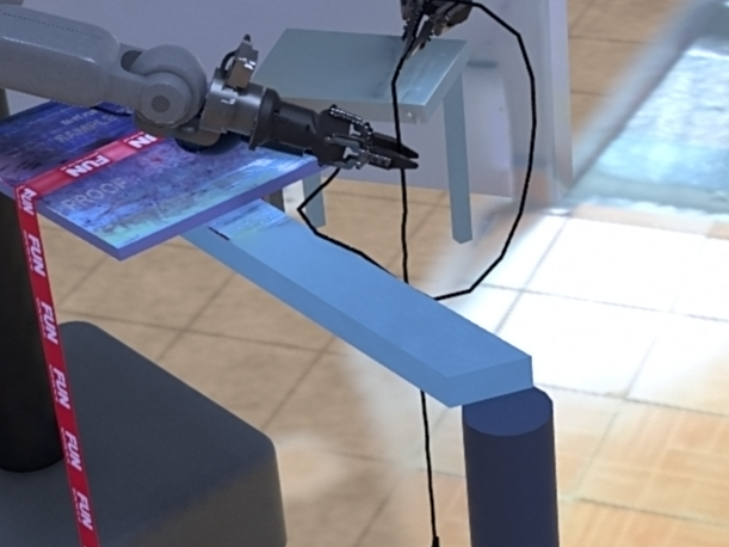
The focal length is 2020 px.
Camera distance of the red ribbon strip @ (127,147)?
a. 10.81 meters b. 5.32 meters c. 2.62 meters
c.
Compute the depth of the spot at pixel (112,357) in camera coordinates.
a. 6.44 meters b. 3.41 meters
b.
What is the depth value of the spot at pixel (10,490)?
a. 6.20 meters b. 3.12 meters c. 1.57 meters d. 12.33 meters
b.
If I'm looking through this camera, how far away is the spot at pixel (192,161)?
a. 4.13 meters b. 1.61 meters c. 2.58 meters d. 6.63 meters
c.
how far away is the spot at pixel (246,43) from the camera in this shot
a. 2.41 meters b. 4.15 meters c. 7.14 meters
a.
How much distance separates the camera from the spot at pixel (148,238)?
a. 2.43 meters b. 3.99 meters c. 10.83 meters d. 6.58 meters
a.
